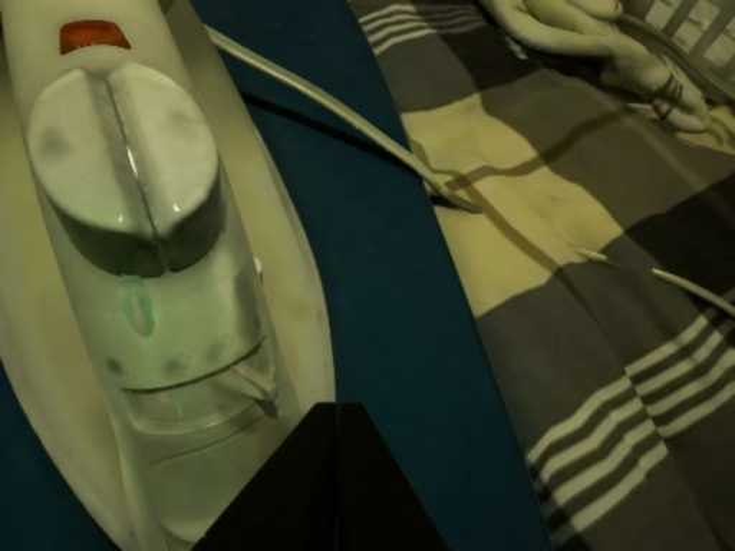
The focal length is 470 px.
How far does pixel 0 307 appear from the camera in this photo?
150 mm

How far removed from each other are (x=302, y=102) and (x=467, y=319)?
156mm

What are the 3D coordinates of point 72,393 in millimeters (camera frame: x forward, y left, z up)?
(134, 85, -34)

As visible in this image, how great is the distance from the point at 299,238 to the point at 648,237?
0.218m

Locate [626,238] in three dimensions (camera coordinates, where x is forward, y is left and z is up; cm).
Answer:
(27.9, -15.5, 2.2)

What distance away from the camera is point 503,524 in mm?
174

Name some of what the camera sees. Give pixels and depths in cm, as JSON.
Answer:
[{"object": "iron cable", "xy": [319, 96], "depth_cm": 24.2}, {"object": "white sock", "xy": [681, 109], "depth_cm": 35.4}]

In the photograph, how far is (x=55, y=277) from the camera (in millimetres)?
145

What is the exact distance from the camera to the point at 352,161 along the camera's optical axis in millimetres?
255

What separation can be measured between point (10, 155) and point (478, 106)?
0.297m

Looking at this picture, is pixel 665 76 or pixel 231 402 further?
pixel 665 76

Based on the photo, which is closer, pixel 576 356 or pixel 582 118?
pixel 576 356

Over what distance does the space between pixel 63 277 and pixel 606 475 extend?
21.5 cm

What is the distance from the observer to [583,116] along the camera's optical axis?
0.335 meters

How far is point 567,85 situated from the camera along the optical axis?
1.197 ft

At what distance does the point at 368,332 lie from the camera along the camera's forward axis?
203 mm

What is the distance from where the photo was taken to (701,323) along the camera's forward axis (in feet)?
0.838

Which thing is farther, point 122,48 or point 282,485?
point 122,48
